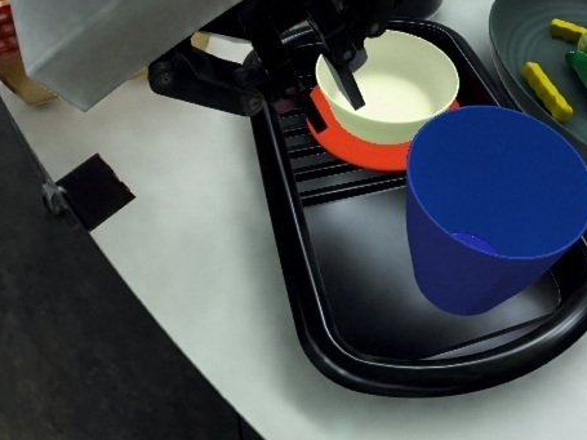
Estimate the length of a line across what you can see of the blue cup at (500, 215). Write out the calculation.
Actual size ≈ 8.5 cm
Opposite edges: (500, 107), (500, 303)
Apparent size = 303 - 107 = 196 px
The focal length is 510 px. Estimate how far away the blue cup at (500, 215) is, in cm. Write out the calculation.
Distance = focal length · actual size / apparent size = 510 · 8.5 / 196 = 22.1 cm
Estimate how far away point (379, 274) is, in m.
0.25
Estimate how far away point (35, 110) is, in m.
0.32
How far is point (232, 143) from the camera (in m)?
0.30
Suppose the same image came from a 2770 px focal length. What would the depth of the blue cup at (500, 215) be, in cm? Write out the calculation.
Distance = focal length · actual size / apparent size = 2770 · 8.5 / 196 = 120.1 cm
